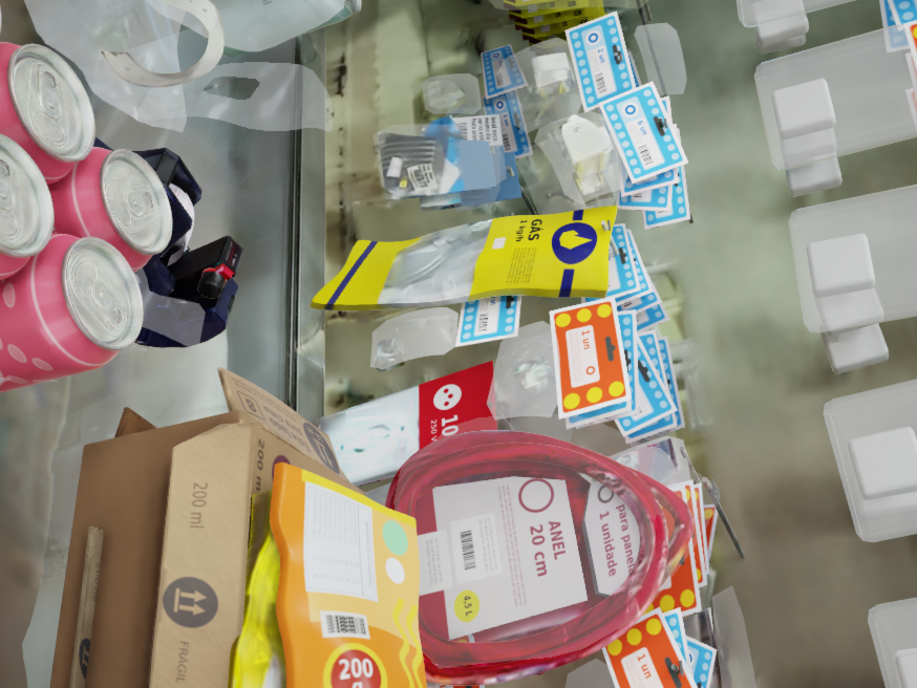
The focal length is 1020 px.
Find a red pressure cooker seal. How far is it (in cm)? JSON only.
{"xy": [512, 553], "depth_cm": 71.8}
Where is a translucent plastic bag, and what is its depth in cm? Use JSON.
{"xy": [126, 55], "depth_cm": 67.1}
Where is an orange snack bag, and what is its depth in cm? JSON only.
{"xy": [344, 657], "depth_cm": 57.0}
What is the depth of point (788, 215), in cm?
96.5
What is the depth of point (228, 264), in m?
0.696
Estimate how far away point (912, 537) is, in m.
0.821
